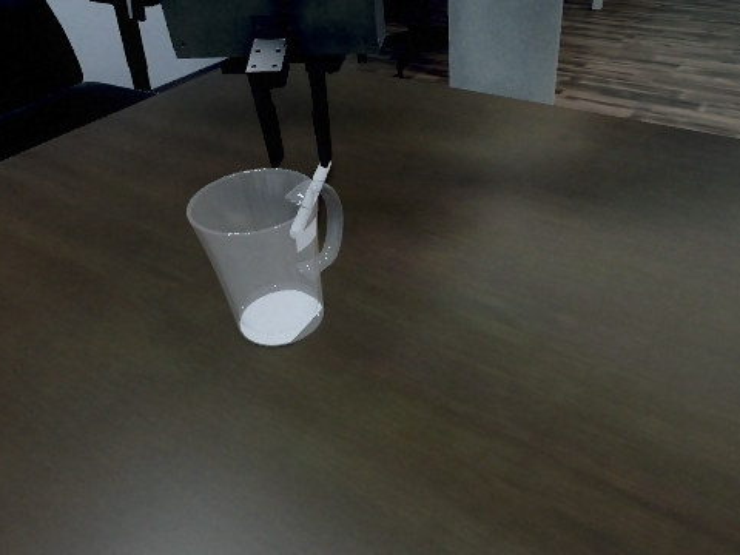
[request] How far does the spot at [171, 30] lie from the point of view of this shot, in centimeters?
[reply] 49.1 cm
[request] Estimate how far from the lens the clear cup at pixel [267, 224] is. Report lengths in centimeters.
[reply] 45.4 cm
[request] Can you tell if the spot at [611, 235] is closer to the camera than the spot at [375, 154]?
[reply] yep
